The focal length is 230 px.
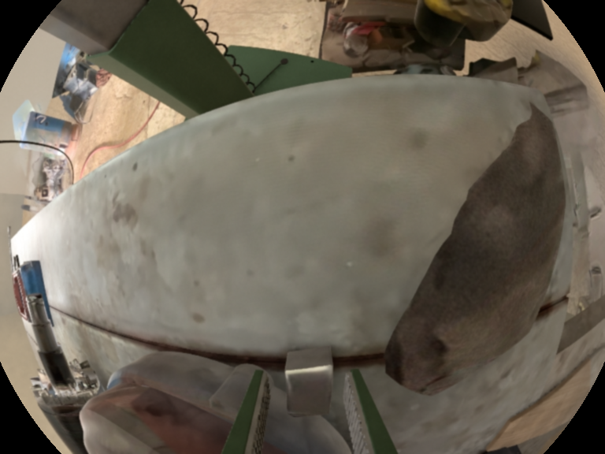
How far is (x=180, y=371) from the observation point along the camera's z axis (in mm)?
120

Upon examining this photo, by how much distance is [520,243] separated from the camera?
9.6 centimetres

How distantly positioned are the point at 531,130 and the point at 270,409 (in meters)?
0.274

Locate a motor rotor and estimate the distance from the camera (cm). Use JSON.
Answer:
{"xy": [90, 372], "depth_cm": 17.7}

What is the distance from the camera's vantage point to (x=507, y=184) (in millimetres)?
101

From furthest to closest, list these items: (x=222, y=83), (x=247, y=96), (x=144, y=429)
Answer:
(x=247, y=96) > (x=222, y=83) > (x=144, y=429)

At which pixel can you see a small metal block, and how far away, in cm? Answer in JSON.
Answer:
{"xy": [302, 386], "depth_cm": 11.4}

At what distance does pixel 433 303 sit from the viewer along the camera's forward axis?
0.368ft

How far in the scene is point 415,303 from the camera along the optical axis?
120mm

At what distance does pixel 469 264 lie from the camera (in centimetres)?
10.8

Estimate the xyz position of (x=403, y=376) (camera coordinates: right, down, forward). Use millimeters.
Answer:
(67, 99, 118)

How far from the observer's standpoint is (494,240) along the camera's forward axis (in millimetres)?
102

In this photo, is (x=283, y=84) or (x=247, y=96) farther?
(x=283, y=84)

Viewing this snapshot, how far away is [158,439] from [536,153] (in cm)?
29.7

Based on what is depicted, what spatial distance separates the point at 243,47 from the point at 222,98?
490mm

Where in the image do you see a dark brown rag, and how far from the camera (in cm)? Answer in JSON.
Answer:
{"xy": [432, 341], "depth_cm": 10.6}

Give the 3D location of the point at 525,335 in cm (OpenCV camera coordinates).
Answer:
(17.5, 8.5, 10.2)

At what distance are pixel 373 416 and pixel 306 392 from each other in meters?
0.053

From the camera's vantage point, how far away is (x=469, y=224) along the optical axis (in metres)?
0.112

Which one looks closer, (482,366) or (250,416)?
(250,416)
